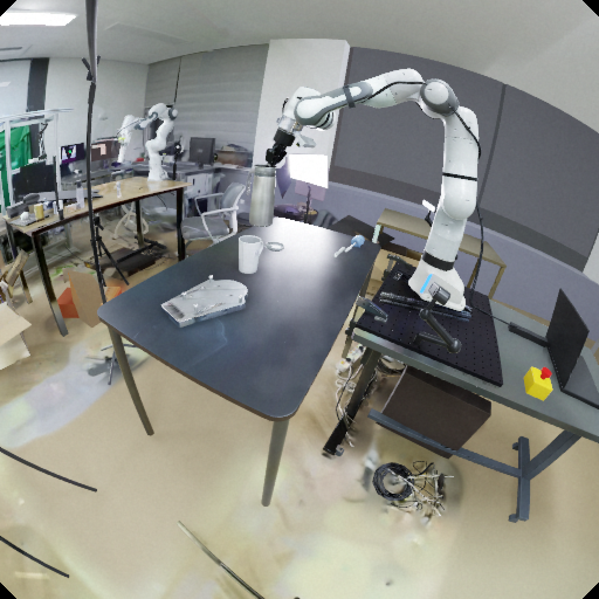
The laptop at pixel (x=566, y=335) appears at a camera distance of 673 mm.
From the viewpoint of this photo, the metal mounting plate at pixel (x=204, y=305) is 807 mm away.
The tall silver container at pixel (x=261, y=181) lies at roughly 955 mm from the camera.
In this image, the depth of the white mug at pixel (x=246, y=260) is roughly 1023 mm.
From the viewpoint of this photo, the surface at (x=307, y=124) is 766 mm away.
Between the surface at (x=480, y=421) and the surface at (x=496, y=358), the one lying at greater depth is the surface at (x=480, y=421).
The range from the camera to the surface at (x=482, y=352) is 740 mm.
